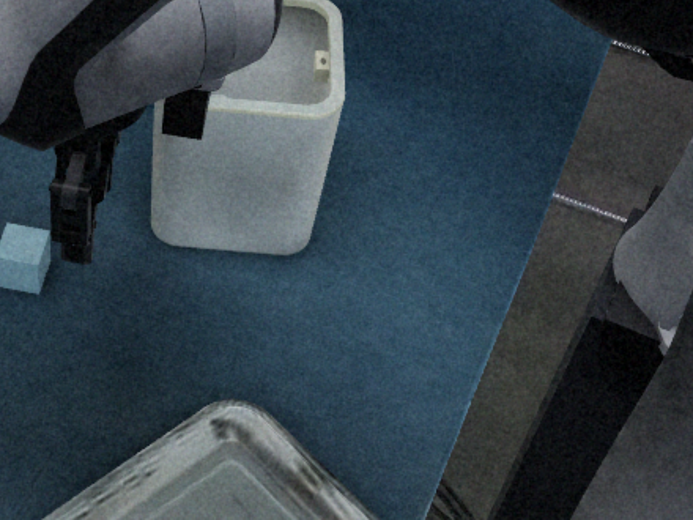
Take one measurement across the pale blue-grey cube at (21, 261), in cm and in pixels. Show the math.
True span ≈ 5.0 cm
Edges: (16, 289), (28, 227)
Span in the image = √((28 − 16)² + (289 − 227)²) = 63 px
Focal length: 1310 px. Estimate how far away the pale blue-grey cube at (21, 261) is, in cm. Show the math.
Distance = focal length × true span ÷ span in the image = 1310 × 5.0 ÷ 63 = 104.0 cm
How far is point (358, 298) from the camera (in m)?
1.055
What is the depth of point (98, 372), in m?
0.986
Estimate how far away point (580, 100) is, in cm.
124.1
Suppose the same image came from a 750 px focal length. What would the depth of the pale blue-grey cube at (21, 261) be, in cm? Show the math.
Distance = focal length × true span ÷ span in the image = 750 × 5.0 ÷ 63 = 59.5 cm
